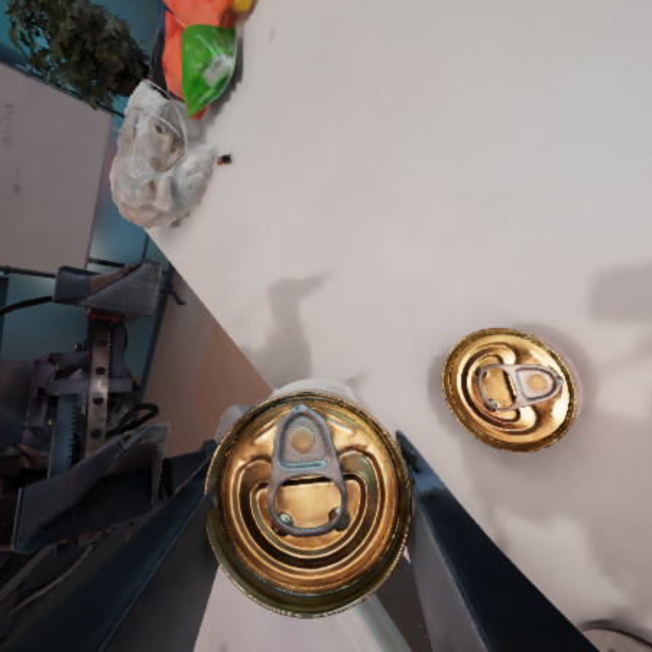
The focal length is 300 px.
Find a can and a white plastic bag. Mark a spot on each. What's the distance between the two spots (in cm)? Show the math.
Can: pixel (321, 472), depth ~ 7.9 cm
White plastic bag: pixel (143, 182), depth ~ 52.1 cm
Offset in the image plane ~ 41.2 cm
Depth offset = 52.1 - 7.9 = 44.2 cm
Distance = sqrt(offset in the image plane**2 + depth offset**2) = sqrt(41.2**2 + 44.2**2) = 60.4 cm
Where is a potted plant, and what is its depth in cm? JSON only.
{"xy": [81, 44], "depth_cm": 55.7}
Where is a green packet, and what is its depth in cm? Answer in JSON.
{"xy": [208, 49], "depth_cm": 45.9}
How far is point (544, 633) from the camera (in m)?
0.05
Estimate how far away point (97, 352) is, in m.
0.20
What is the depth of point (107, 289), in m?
0.19
